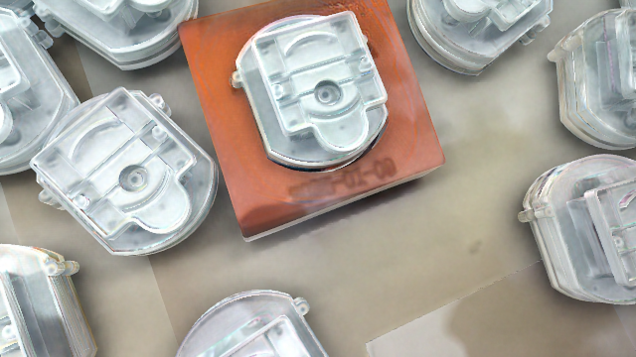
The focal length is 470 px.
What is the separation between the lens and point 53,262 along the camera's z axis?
190 mm

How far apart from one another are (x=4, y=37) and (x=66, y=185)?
82 millimetres

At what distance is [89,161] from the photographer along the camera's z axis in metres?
0.18

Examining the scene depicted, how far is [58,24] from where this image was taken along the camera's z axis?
22.3 cm

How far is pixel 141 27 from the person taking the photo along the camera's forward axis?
0.712 ft

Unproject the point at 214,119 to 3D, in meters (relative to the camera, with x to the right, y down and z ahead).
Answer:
(-0.046, -0.026, 0.209)

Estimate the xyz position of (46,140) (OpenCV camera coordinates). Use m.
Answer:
(-0.114, -0.016, 0.199)

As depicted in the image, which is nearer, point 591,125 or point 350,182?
point 350,182

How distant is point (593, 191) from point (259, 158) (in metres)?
0.14

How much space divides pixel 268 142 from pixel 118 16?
8.7cm

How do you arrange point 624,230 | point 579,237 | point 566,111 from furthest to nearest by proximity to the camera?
point 566,111
point 579,237
point 624,230

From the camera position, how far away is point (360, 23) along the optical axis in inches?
8.94

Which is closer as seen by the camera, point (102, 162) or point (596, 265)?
point (102, 162)

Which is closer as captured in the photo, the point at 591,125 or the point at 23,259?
the point at 23,259

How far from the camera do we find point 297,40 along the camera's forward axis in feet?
0.62

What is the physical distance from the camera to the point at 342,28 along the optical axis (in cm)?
20.0

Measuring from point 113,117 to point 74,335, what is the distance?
0.291 feet

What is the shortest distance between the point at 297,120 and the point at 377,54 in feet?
0.20

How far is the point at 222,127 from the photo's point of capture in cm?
20.9

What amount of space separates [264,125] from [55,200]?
0.09 meters

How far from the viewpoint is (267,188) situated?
207 millimetres

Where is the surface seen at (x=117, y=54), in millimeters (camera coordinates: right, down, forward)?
(-90, -56, 213)

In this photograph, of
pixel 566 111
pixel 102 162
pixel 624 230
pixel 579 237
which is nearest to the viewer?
pixel 102 162
